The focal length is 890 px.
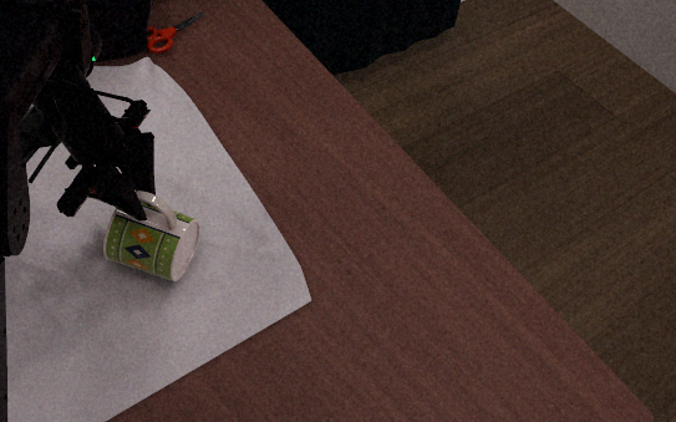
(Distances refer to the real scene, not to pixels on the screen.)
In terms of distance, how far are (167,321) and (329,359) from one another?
0.190 meters

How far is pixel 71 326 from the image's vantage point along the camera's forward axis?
3.382 feet

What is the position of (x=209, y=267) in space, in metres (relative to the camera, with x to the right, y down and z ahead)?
(-0.152, 0.069, 1.104)

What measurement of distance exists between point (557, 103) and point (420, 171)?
55.88 inches

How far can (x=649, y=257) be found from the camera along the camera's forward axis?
2190 mm

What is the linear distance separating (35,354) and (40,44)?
0.372 meters

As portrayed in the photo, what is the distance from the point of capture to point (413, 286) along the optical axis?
1118 millimetres

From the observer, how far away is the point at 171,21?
1.411m

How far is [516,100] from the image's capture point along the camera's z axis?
99.98 inches

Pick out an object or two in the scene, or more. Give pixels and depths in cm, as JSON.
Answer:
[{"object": "coffee cup", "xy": [164, 258], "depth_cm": 103.2}]

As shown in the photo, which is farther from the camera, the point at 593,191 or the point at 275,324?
the point at 593,191

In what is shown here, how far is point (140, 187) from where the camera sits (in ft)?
3.379

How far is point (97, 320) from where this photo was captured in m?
1.039

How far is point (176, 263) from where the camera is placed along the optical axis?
105.1cm

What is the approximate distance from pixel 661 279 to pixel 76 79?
65.09 inches

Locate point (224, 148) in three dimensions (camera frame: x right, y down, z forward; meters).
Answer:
(-0.150, -0.084, 1.244)
